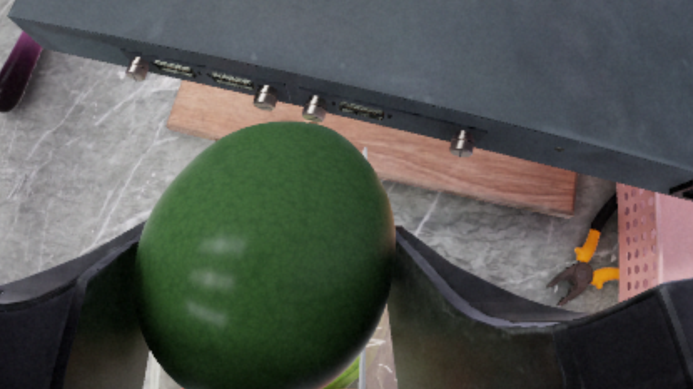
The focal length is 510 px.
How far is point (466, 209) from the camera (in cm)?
49.0
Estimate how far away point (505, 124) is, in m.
0.199
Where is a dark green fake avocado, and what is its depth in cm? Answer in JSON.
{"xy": [298, 202], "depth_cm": 10.8}
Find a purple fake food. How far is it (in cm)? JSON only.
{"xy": [24, 62], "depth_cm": 57.8}
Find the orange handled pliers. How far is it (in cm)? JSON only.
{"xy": [576, 276], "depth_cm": 44.1}
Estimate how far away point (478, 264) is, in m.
0.470
